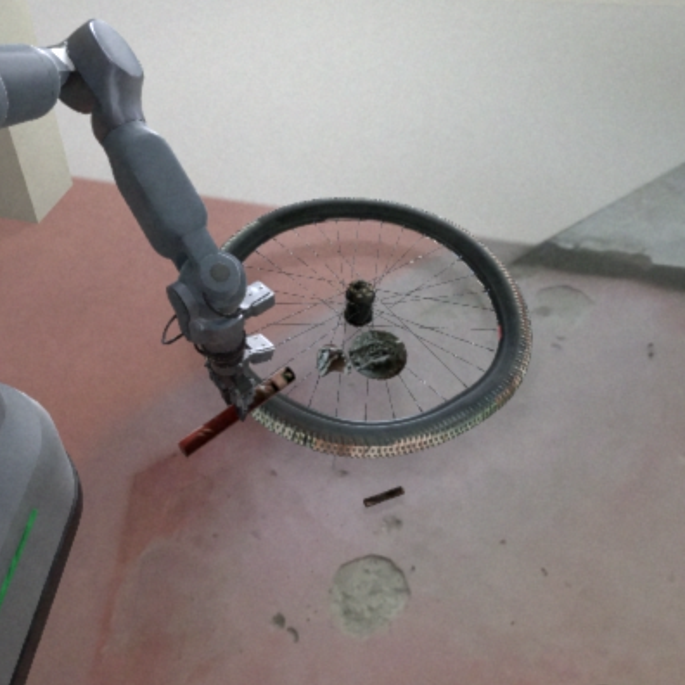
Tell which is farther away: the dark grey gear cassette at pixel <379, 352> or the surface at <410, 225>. the surface at <410, 225>
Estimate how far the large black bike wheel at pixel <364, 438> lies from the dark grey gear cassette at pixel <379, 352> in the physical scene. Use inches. roughly 7.4 inches
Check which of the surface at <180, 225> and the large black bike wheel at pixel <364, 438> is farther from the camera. the large black bike wheel at pixel <364, 438>
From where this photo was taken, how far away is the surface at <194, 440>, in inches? roughly 39.8 inches
